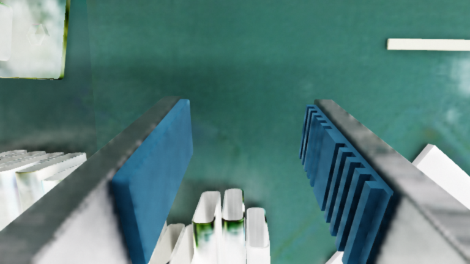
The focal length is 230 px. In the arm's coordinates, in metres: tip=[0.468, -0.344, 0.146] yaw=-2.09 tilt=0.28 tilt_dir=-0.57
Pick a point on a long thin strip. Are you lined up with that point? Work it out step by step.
Long thin strip: at (458, 45)
Where the gripper would land: (243, 114)
Offset right in the image ≈ 0.124 m
Offset up in the image ≈ 0.045 m
Image right, in the arm's axes = (cos(yaw), sin(yaw)) = (cos(-2.09), sin(-2.09)) = (-0.496, -0.868)
Image up, in the arm's axes = (-sin(yaw), cos(yaw)) = (0.868, -0.496)
Move = offset right × image right + offset up × image up = 0.124 × (-0.496, -0.868) + 0.045 × (0.868, -0.496) = (-0.022, -0.130) m
New position = tip + move = (0.468, -0.344) + (-0.022, -0.130) = (0.446, -0.474) m
Length of the move = √((-0.022)² + (-0.130)²) = 0.132 m
Lined up (within 0.02 m)? 0.132 ≥ 0.02, so no
